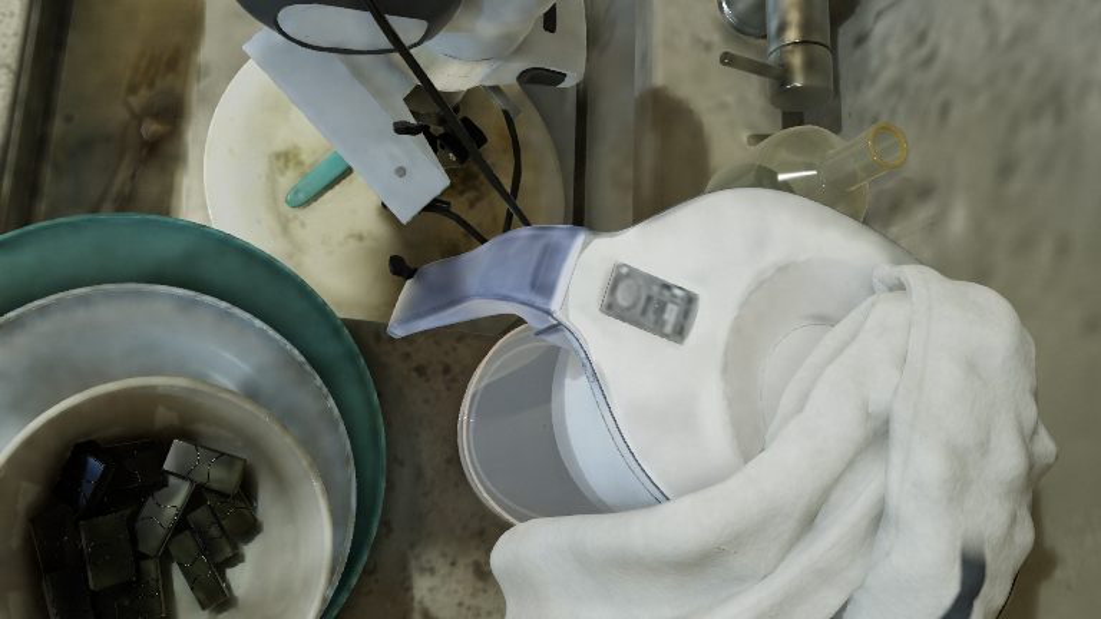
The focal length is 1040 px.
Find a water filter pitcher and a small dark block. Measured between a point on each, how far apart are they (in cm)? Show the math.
Water filter pitcher: pixel (534, 432), depth ≈ 48.1 cm
Small dark block: pixel (86, 473), depth ≈ 49.3 cm
Offset across the image ≈ 21.3 cm
Depth offset = 49.3 - 48.1 = 1.2 cm
Total distance = sqrt(offset across the image^2 + depth offset^2) = sqrt(21.3^2 + 1.2^2) = 21.3 cm
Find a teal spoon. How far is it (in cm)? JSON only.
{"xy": [336, 165], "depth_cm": 77.1}
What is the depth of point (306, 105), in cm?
58.6
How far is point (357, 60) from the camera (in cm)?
59.1
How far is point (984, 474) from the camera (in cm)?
36.2
